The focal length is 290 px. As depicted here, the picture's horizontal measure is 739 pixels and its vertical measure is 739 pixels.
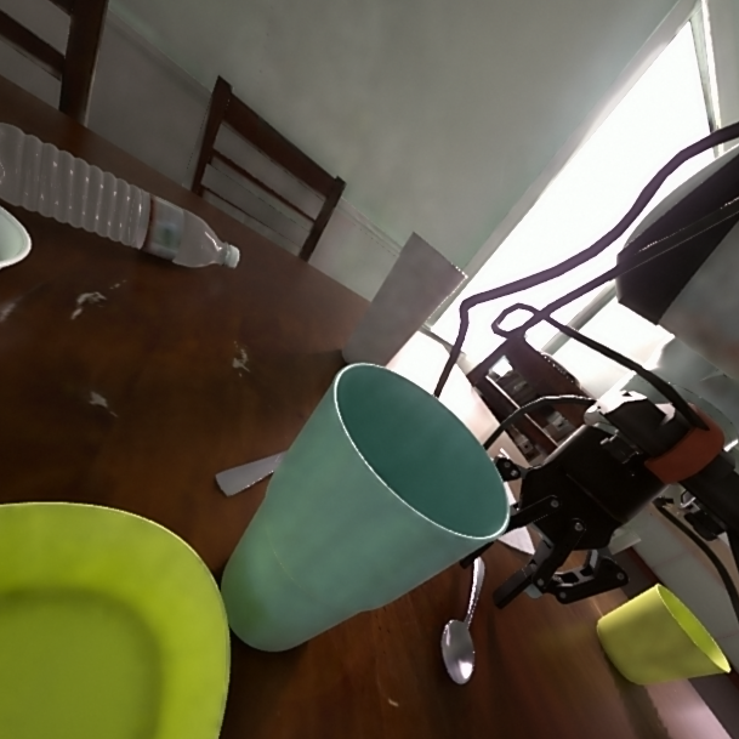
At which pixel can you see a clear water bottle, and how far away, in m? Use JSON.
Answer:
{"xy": [119, 216], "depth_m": 0.332}

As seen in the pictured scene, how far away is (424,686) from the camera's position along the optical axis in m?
0.159

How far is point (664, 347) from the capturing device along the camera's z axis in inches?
9.38

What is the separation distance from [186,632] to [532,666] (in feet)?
0.909

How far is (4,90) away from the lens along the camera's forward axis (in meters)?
0.508

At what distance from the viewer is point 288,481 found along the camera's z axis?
0.103 metres

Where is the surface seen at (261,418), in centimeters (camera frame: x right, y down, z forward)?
(-9.5, 4.9, 27.0)

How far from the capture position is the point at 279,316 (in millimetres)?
455

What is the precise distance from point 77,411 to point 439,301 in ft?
1.230

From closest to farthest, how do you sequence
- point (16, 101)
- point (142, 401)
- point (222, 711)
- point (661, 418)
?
point (222, 711) → point (661, 418) → point (142, 401) → point (16, 101)

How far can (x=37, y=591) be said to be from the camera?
11.9 cm

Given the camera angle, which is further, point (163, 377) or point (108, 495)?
point (163, 377)

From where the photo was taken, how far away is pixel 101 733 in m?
0.097

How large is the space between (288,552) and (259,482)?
0.429 feet

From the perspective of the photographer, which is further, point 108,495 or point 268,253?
point 268,253

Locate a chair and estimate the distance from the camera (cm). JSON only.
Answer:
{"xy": [84, 45], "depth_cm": 70.2}

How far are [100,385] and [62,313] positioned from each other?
0.077 metres

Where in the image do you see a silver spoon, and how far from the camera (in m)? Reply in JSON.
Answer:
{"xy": [458, 669], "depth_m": 0.173}

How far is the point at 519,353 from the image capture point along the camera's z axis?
2.748ft

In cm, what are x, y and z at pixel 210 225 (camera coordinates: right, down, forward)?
(-27.5, -24.4, 57.9)
